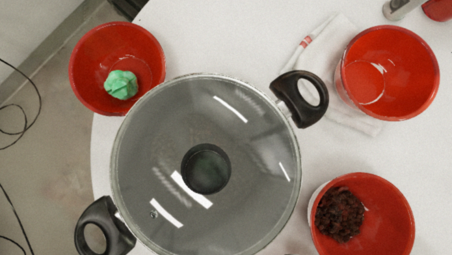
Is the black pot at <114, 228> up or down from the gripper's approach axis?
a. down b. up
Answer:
a.
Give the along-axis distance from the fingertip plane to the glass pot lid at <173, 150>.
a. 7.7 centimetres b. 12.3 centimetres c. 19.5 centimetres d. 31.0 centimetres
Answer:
b.
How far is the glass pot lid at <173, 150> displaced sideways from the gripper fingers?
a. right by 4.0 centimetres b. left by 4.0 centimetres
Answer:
b.
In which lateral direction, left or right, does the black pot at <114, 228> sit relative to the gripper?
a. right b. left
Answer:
b.
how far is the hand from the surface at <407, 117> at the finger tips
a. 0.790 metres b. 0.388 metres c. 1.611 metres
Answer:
b.
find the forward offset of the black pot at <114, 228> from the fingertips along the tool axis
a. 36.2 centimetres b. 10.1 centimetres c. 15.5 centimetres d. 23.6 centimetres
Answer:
b.
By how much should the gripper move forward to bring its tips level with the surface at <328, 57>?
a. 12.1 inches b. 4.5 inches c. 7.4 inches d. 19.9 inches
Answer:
a.
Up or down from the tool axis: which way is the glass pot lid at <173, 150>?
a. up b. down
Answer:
b.
